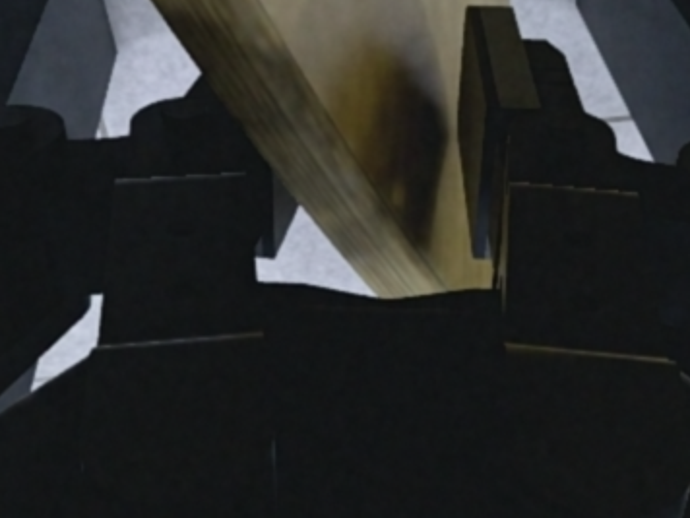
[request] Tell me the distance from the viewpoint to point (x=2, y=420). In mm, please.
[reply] 79 millimeters
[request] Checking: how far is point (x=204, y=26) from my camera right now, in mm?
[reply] 92 millimeters
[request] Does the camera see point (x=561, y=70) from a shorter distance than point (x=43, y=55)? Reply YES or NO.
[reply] YES
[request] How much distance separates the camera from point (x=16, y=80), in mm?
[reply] 716 millimeters
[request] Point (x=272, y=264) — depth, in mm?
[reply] 1221 millimeters
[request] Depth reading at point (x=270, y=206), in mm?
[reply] 130 millimeters
